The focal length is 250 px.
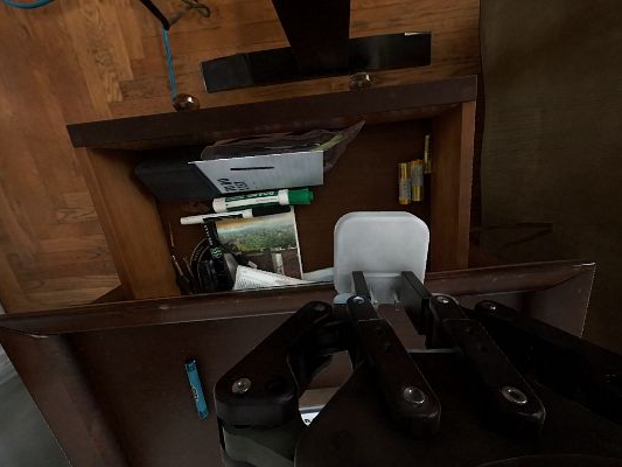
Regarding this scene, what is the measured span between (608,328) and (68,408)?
0.79 m

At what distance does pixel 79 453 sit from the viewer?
0.29 metres

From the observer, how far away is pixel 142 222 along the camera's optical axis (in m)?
0.32

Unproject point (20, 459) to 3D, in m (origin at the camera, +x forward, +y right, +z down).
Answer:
(1.138, -1.177, 0.924)

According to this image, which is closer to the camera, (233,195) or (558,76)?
(233,195)

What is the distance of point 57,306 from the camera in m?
1.10

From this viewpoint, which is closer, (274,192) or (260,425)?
(260,425)

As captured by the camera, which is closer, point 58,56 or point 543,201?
point 543,201

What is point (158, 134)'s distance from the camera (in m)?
0.25

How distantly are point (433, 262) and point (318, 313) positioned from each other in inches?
10.34

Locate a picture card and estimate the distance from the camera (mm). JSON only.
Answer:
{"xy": [280, 235], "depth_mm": 335}

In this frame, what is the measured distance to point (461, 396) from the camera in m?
0.07

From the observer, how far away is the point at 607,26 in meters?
0.36

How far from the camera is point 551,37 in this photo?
457 mm

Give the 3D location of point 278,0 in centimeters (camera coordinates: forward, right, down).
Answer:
(35.1, -4.2, -31.6)

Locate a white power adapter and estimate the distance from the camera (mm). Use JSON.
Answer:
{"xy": [370, 250], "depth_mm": 159}

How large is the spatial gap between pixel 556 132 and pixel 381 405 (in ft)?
2.20

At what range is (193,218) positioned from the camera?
32.5 cm

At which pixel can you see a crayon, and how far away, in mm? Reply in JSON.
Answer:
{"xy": [196, 390], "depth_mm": 275}

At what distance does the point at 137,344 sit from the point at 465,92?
39.3cm
